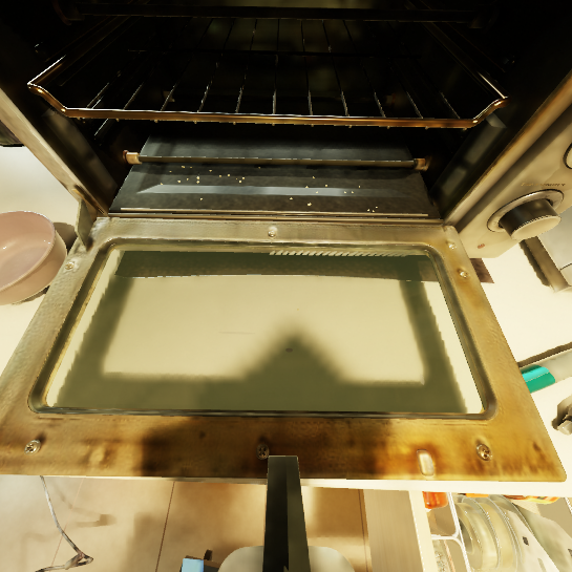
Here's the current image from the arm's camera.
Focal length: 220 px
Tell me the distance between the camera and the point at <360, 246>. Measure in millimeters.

Approximately 205 millimetres.

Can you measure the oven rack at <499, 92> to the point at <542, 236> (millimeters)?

Approximately 211 millimetres.

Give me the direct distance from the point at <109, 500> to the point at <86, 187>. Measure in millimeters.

Approximately 1229 millimetres.

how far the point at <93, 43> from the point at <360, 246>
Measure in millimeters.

Approximately 282 millimetres.

